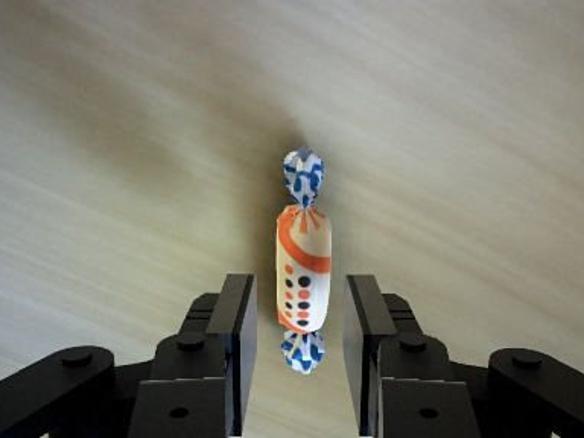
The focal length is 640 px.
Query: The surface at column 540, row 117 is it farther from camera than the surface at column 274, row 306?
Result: no
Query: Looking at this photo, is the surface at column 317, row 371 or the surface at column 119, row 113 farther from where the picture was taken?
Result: The surface at column 317, row 371, by depth.
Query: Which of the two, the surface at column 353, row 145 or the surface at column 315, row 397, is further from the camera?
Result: The surface at column 315, row 397 is farther.
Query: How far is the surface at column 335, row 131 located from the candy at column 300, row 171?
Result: About 15 millimetres, straight-line.
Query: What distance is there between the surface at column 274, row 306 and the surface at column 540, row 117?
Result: Estimated: 91 millimetres.
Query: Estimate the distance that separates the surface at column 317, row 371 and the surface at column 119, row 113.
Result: Straight line: 104 millimetres.
